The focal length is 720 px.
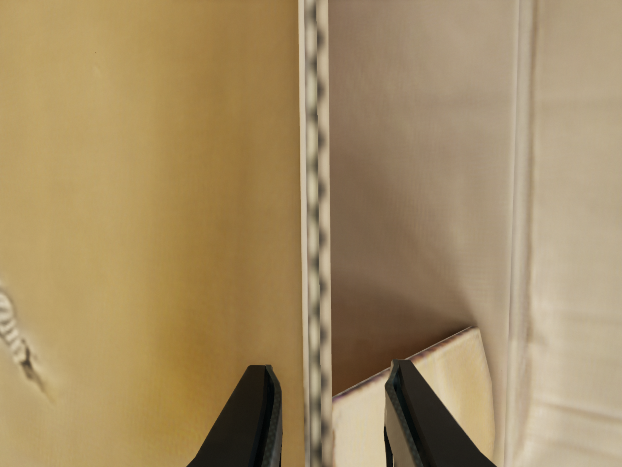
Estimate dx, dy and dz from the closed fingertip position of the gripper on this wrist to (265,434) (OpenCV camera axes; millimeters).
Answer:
(-12, 1, -21)

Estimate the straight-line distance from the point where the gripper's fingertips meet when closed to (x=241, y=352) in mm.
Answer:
45

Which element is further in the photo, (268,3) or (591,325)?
(591,325)

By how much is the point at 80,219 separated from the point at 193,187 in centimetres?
5.0

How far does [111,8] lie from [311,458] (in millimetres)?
142

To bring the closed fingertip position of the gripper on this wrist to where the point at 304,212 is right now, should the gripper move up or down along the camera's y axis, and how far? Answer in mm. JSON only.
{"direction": "up", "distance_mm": 34}

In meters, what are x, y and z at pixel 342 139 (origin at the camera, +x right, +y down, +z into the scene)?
(0.013, -0.039, 0.297)

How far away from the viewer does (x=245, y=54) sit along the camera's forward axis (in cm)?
16.6

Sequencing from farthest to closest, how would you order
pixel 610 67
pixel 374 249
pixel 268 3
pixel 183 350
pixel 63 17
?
pixel 374 249, pixel 610 67, pixel 63 17, pixel 183 350, pixel 268 3

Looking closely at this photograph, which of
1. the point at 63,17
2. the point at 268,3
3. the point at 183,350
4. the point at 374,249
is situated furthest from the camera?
the point at 374,249

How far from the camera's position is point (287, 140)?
16.1cm

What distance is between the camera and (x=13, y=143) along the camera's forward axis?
0.231m

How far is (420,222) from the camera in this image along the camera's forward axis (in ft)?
0.907

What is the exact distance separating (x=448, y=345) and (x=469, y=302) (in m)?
0.033

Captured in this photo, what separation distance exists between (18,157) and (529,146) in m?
0.170

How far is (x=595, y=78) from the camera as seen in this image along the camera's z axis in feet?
0.765

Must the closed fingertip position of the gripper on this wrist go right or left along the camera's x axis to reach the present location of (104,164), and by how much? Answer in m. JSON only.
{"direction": "left", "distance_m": 0.063}

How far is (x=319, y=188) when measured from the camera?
0.099 m

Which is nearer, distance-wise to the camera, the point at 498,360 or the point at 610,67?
the point at 610,67

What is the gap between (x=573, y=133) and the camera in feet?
0.784

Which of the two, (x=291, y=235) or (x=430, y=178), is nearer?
(x=291, y=235)

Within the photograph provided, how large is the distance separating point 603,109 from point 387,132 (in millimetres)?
82

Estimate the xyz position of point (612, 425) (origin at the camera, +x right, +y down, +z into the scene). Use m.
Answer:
(0.099, 0.063, 0.236)

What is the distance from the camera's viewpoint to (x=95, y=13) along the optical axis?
0.199 m

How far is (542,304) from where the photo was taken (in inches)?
9.78

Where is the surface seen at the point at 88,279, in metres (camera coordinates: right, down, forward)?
(-0.066, 0.014, 0.212)
